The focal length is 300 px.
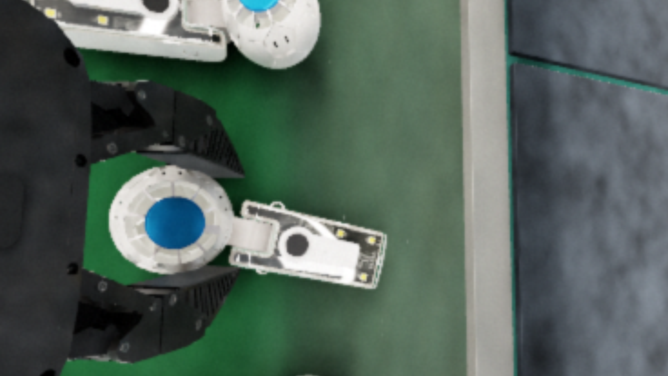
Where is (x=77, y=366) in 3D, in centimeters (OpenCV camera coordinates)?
(-16.5, 11.6, 18.9)

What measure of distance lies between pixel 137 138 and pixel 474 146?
0.880ft

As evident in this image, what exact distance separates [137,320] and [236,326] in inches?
4.89

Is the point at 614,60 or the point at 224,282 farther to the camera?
the point at 614,60

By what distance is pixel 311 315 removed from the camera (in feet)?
0.76

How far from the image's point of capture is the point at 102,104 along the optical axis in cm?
9.8

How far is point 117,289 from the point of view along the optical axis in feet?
0.32

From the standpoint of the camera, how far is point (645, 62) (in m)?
0.35

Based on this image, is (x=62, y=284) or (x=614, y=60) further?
(x=614, y=60)

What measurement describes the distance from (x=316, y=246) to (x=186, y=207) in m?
0.08

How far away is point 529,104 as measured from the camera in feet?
0.97

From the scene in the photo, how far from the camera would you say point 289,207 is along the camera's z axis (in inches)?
9.40

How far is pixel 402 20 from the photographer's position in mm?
289

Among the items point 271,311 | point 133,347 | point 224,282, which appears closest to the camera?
point 133,347

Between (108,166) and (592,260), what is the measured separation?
17.53 inches

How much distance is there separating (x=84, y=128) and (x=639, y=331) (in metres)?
0.49

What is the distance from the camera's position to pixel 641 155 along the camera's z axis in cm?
33.6

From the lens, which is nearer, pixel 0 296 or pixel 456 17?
pixel 0 296

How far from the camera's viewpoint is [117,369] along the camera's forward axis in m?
0.19

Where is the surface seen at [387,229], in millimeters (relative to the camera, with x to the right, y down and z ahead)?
(49, 39, 260)

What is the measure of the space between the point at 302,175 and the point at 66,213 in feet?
0.60

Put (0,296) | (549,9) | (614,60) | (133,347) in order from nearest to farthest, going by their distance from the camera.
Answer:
(0,296) → (133,347) → (549,9) → (614,60)

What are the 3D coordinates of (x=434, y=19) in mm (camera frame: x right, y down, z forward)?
(100, -162, 300)
